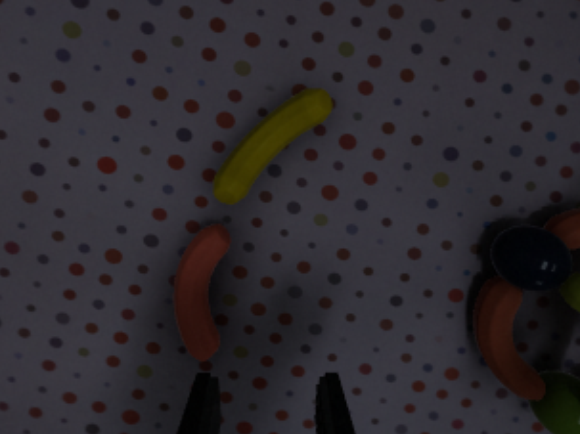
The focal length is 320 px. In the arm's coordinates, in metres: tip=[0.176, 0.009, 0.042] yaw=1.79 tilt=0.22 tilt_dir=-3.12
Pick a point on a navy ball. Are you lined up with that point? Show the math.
Navy ball: at (533, 266)
Where the gripper would land: (264, 292)
Offset right in the picture ≈ 0.134 m
Offset up in the picture ≈ 0.026 m
Picture right, in the arm's axes = (cos(yaw), sin(yaw)) = (cos(1.79), sin(1.79)) = (-0.217, 0.976)
Picture up, in the arm's axes = (-sin(yaw), cos(yaw)) = (-0.976, -0.217)
Move = offset right × picture right + offset up × picture up = 0.134 × (-0.217, 0.976) + 0.026 × (-0.976, -0.217) = (-0.054, 0.125) m
New position = tip + move = (0.176, 0.009) + (-0.054, 0.125) = (0.122, 0.134) m
Length of the move = √((-0.054)² + 0.125²) = 0.136 m
Lined up (within 0.02 m)? 0.136 ≥ 0.02, so no
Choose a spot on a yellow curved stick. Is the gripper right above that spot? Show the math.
Yellow curved stick: at (311, 106)
Where the gripper would land: (264, 292)
Offset right in the picture ≈ 0.022 m
Offset up in the picture ≈ 0.105 m
Picture right, in the arm's axes = (cos(yaw), sin(yaw)) = (cos(1.79), sin(1.79)) = (-0.217, 0.976)
Picture up, in the arm's axes = (-sin(yaw), cos(yaw)) = (-0.976, -0.217)
Move = offset right × picture right + offset up × picture up = 0.022 × (-0.217, 0.976) + 0.105 × (-0.976, -0.217) = (-0.107, -0.001) m
New position = tip + move = (0.176, 0.009) + (-0.107, -0.001) = (0.069, 0.008) m
Length of the move = √((-0.107)² + (-0.001)²) = 0.107 m
Lined up (within 0.02 m)? 0.107 ≥ 0.02, so no
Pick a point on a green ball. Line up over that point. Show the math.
Green ball: at (577, 419)
Where the gripper would land: (264, 292)
Offset right in the picture ≈ 0.165 m
Offset up in the picture ≈ -0.059 m
Picture right, in the arm's axes = (cos(yaw), sin(yaw)) = (cos(1.79), sin(1.79)) = (-0.217, 0.976)
Picture up, in the arm's axes = (-sin(yaw), cos(yaw)) = (-0.976, -0.217)
Move = offset right × picture right + offset up × picture up = 0.165 × (-0.217, 0.976) + (-0.059) × (-0.976, -0.217) = (0.022, 0.174) m
New position = tip + move = (0.176, 0.009) + (0.022, 0.174) = (0.198, 0.183) m
Length of the move = √(0.022² + 0.174²) = 0.175 m
Lined up to begin with (within 0.02 m)? 0.175 ≥ 0.02, so no
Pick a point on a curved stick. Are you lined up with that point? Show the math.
Curved stick: at (494, 339)
Where the gripper would land: (264, 292)
Offset right in the picture ≈ 0.128 m
Offset up in the picture ≈ -0.021 m
Picture right, in the arm's axes = (cos(yaw), sin(yaw)) = (cos(1.79), sin(1.79)) = (-0.217, 0.976)
Picture up, in the arm's axes = (-sin(yaw), cos(yaw)) = (-0.976, -0.217)
Move = offset right × picture right + offset up × picture up = 0.128 × (-0.217, 0.976) + (-0.021) × (-0.976, -0.217) = (-0.007, 0.129) m
New position = tip + move = (0.176, 0.009) + (-0.007, 0.129) = (0.169, 0.138) m
Length of the move = √((-0.007)² + 0.129²) = 0.129 m
Lined up (within 0.02 m)? 0.129 ≥ 0.02, so no
